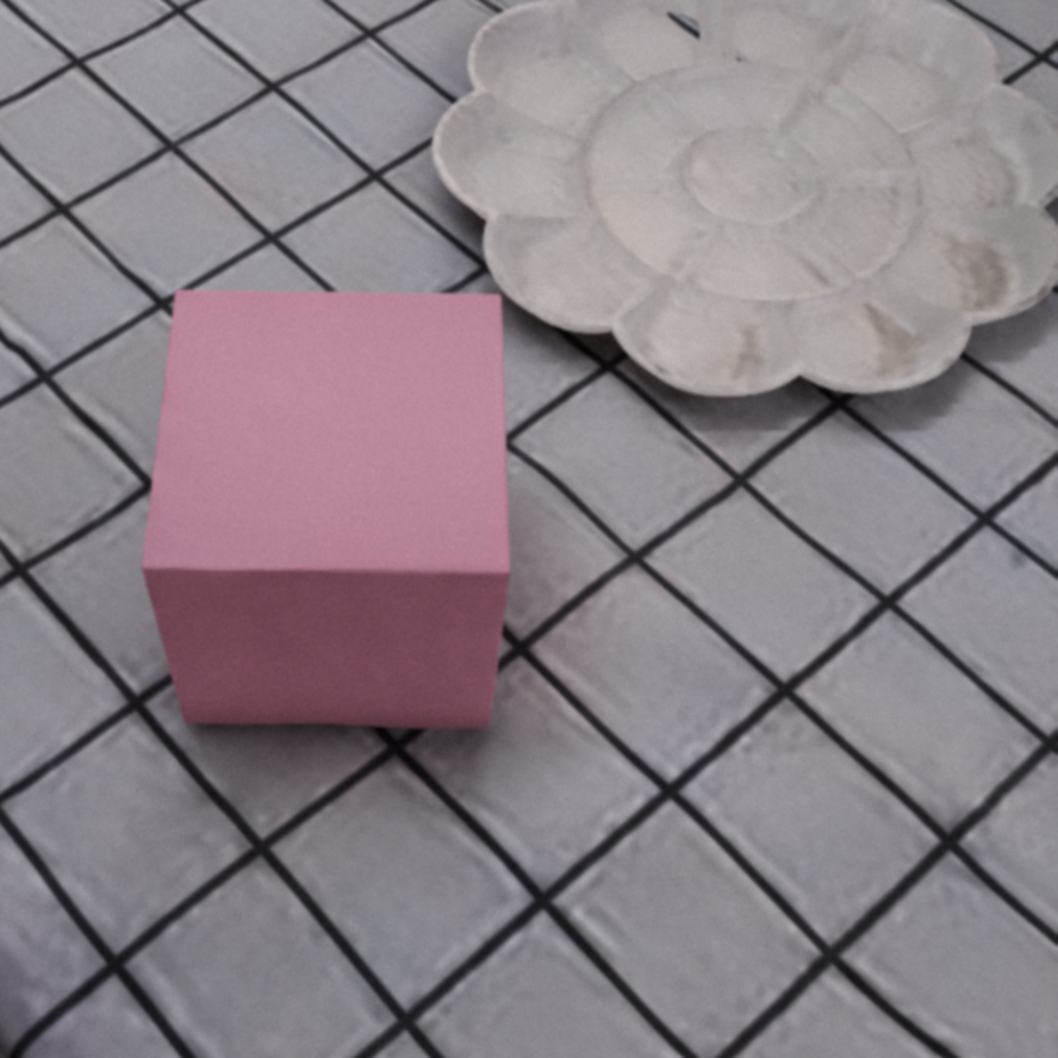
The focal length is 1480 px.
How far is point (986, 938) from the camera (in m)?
0.31
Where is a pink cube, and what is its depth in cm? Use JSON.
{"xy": [288, 505], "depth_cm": 28.6}
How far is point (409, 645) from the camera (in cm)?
30.3
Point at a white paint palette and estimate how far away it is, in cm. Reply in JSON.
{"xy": [686, 243], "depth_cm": 41.4}
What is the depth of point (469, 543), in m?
0.28
